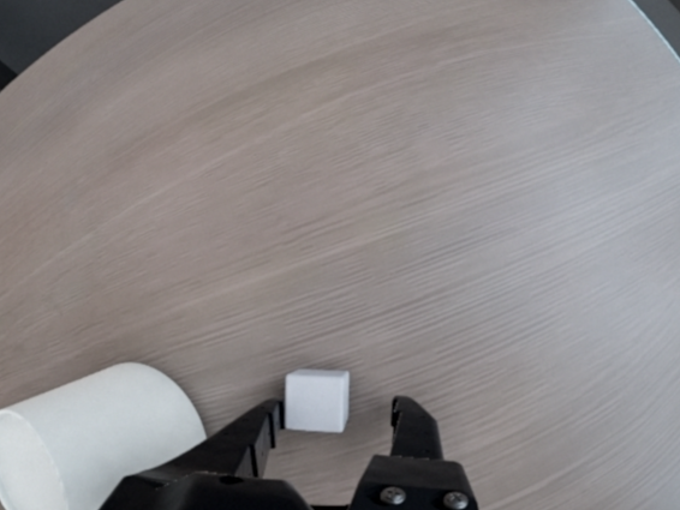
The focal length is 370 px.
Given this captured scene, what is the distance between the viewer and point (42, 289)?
0.525 ft

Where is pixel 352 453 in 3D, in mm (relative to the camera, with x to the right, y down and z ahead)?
(5, 77, 130)

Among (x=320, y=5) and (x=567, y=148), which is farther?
(x=320, y=5)

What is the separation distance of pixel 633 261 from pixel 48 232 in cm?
30.4

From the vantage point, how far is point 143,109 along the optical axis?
0.175 metres

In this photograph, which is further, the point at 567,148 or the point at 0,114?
the point at 0,114

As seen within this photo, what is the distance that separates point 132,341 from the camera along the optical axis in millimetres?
148

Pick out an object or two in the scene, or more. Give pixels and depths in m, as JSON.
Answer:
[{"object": "white block", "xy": [310, 406], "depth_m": 0.115}]

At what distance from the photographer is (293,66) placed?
0.552 ft

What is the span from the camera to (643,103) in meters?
0.145

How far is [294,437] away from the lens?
0.133 metres

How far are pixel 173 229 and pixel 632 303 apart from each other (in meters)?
0.210

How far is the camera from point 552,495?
11.5 cm

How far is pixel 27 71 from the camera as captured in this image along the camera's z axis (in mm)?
208

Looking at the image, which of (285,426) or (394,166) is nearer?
(285,426)

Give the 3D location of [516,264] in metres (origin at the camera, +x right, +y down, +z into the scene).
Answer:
(0.071, 0.004, 0.137)

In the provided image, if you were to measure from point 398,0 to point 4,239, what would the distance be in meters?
0.287

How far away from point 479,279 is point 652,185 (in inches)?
4.35
